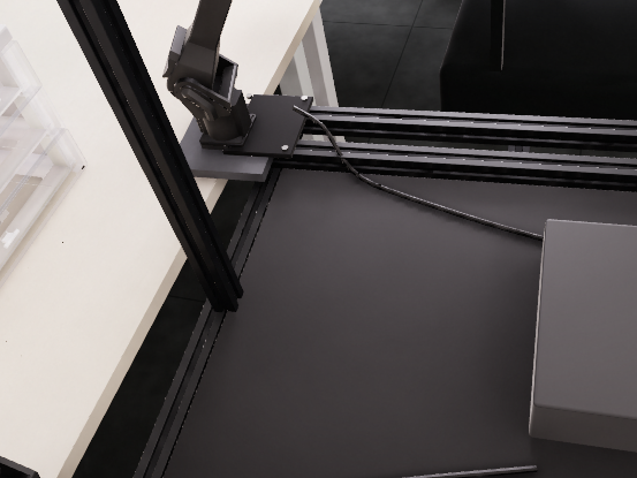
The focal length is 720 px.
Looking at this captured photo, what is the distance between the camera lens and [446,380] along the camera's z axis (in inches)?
29.76

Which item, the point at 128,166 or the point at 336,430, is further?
the point at 128,166

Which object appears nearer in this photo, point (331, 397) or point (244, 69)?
point (331, 397)

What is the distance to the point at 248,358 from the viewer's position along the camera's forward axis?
817 mm

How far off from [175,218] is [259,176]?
0.251 m

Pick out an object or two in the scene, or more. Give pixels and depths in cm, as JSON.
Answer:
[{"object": "dark grey cable", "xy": [502, 228], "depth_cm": 86.6}]

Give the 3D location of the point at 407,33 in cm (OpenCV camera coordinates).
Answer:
(30.0, -69.3, 240.2)

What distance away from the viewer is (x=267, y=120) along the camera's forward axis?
1027 mm

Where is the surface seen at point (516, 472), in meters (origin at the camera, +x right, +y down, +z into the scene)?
(0.190, 0.225, 0.676)

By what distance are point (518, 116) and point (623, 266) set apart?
1.008 ft

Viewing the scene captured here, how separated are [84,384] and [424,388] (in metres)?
0.381

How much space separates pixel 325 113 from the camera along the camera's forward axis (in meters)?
1.036

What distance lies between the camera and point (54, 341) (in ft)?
2.854

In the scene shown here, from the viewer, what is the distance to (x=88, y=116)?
1.139 metres

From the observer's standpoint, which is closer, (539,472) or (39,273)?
(539,472)

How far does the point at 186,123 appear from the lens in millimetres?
1090

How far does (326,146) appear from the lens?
3.233 feet

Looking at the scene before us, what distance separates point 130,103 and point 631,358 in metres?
0.512
